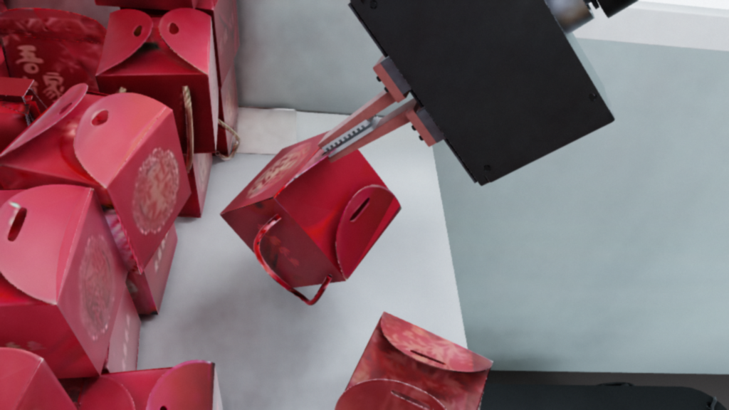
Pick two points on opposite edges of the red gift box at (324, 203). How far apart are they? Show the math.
Actual span: about 12.3 cm
Edges: (263, 267), (366, 160)
Span in pixels = sqrt((366 - 263)^2 + (267 - 160)^2) = 149 px
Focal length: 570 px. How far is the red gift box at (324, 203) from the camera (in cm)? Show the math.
Distance from the camera = focal length * actual span / span in pixels = 570 * 12.3 / 149 = 47.1 cm
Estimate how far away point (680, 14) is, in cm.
63.8
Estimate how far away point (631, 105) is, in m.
0.762
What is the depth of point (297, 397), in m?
0.489
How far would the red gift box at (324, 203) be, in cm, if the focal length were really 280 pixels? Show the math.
Distance from the camera = focal length * actual span / span in pixels = 280 * 12.3 / 149 = 23.1 cm
